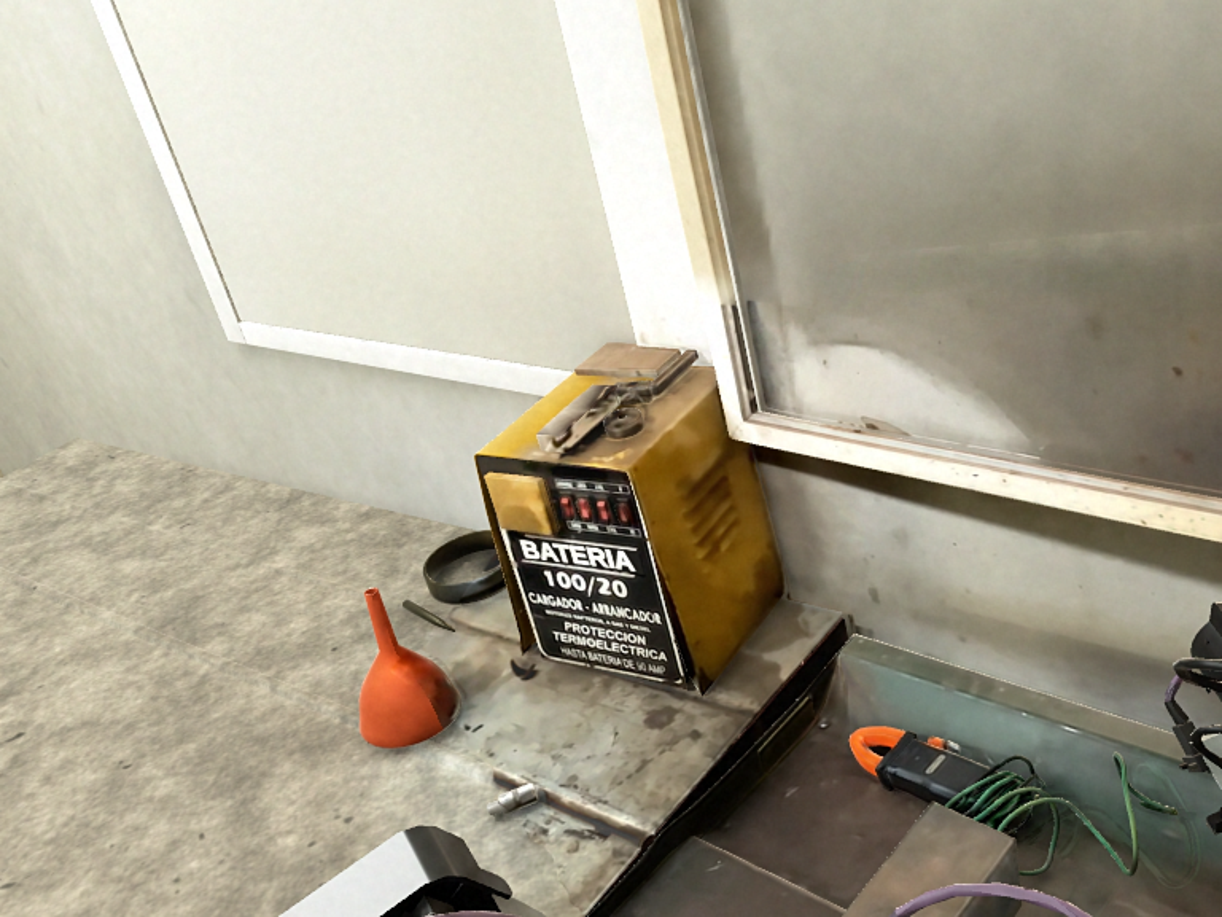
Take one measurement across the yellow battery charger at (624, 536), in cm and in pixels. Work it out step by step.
Real size ≈ 29.9 cm
Endpoints: (501, 567), (766, 502)
Apparent size = √((766 − 501)² + (567 − 502)²) = 273 px
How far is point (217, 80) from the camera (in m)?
1.687
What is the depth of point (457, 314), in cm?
157.6
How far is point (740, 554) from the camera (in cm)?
130.2
